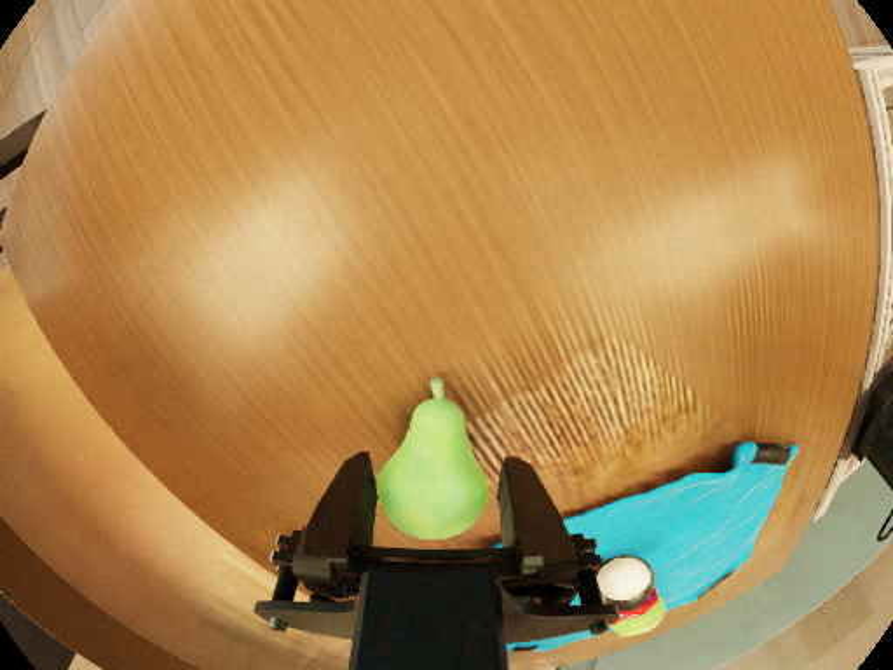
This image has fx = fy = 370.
[INFO] side offset from the gripper to the blue cloth located at (x=724, y=512): right 20.1 cm
[INFO] pixel (x=710, y=93) in-plane fingertip correction: right 9.6 cm / up 14.5 cm
[INFO] Euclidean distance to pixel (x=700, y=260) from fingertips: 12.9 cm
